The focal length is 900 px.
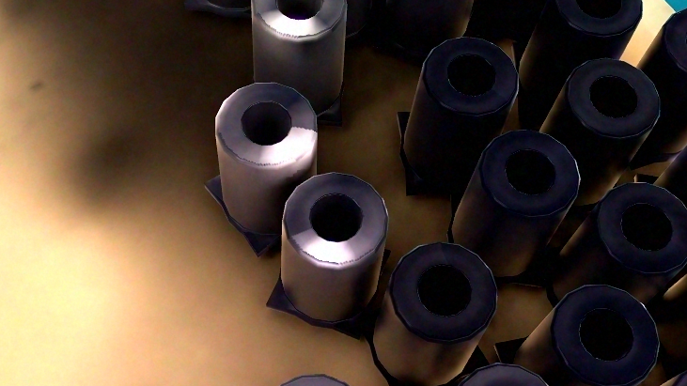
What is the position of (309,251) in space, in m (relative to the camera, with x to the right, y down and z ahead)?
(-0.006, 0.010, 0.159)

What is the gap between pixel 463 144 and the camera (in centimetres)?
18.3

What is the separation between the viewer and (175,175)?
0.668ft

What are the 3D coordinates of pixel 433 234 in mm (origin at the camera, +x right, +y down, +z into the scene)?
(20, 9, 200)

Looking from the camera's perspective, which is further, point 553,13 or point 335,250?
point 553,13

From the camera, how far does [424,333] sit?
0.505 ft

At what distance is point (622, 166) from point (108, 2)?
0.417ft

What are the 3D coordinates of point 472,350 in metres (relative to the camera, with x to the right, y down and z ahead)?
(0.024, 0.029, 0.166)

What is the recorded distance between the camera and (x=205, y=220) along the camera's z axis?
0.199m

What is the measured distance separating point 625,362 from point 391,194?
2.70 inches

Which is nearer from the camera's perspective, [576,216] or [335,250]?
[335,250]

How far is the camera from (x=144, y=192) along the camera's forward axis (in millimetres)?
201

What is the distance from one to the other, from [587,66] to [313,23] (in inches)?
2.17

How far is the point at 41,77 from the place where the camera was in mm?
213

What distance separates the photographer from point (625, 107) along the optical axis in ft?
0.600

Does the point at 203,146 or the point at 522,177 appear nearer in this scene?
the point at 522,177

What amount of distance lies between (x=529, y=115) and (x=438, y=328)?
0.242 ft

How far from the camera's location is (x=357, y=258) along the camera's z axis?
15.9cm

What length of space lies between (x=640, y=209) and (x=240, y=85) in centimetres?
9.6

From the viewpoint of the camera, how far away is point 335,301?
0.568 ft

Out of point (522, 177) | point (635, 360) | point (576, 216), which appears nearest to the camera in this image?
point (635, 360)

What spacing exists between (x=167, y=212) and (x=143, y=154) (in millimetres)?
16

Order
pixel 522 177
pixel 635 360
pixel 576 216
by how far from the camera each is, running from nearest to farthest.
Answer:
pixel 635 360 < pixel 522 177 < pixel 576 216
